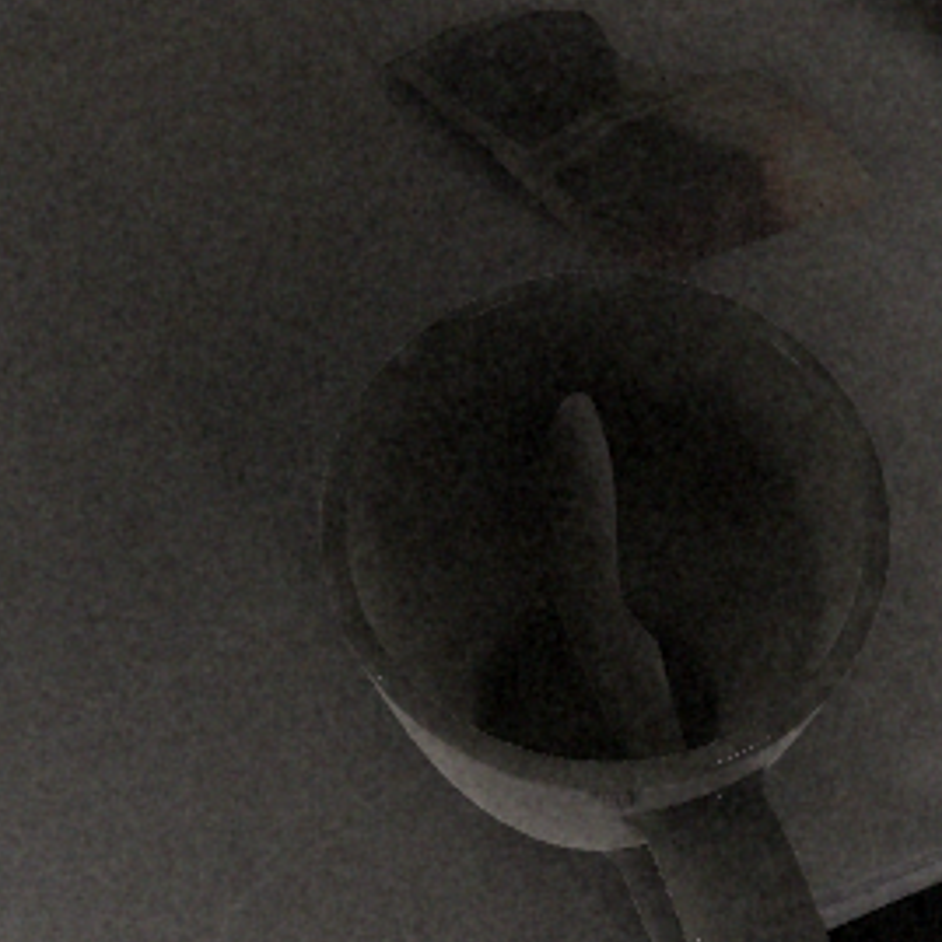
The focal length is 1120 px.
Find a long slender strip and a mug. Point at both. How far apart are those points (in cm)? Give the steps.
Long slender strip: at (586, 509), depth ≈ 15.9 cm
Mug: at (421, 551), depth ≈ 17.8 cm
Offset across the image ≈ 2.4 cm
Depth offset = 17.8 − 15.9 = 1.9 cm
Straight-line distance = √(offset across the image² + depth offset²) = √(2.4² + 1.9²) = 3.1 cm
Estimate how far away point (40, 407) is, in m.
0.280
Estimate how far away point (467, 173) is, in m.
0.284
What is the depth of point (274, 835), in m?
0.230
